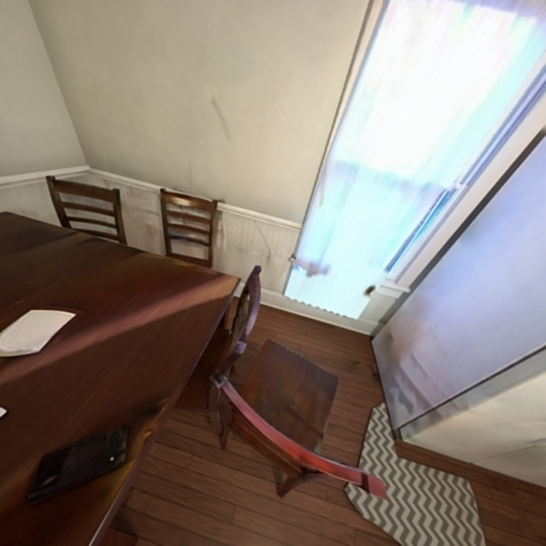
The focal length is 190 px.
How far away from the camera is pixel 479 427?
934mm

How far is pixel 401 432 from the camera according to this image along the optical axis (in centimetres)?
120.1

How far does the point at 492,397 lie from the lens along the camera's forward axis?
0.806m

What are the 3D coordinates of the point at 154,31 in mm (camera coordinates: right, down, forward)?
(-628, -1282, 1019)

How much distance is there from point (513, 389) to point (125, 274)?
1.739 meters

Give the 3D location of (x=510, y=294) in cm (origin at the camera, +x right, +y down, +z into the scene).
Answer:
(104.4, 9.3, 84.3)

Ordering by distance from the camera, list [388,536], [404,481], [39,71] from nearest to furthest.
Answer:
1. [388,536]
2. [404,481]
3. [39,71]

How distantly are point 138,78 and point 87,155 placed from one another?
0.772 meters

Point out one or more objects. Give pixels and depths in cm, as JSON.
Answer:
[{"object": "chair", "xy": [287, 388], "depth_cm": 96.8}, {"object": "phone", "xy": [67, 460], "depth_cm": 44.6}]

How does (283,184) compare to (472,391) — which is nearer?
(472,391)

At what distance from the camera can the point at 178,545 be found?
81.8cm

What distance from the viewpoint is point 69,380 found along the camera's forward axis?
1.885 feet

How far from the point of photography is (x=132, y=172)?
149.8cm

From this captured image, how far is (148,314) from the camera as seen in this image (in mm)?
795

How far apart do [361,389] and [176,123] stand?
229.7 cm

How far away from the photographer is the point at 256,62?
100.5cm

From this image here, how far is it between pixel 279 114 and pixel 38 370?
151.6cm

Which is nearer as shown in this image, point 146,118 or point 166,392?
point 166,392
